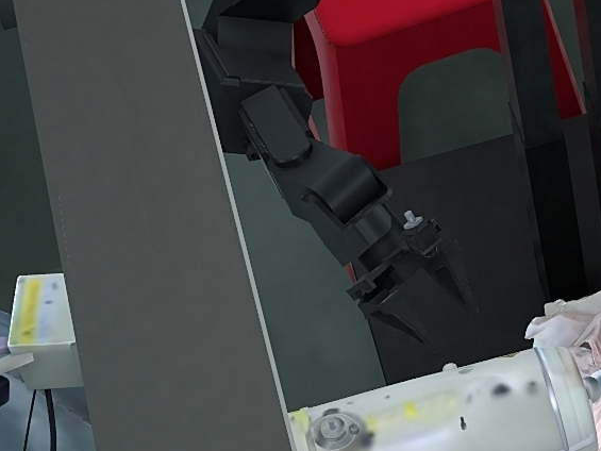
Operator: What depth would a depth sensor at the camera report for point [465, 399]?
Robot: Its depth is about 2.36 m.
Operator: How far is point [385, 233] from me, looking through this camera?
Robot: The depth is 2.52 m.
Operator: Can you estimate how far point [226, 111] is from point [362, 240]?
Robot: Best guess: 0.26 m.
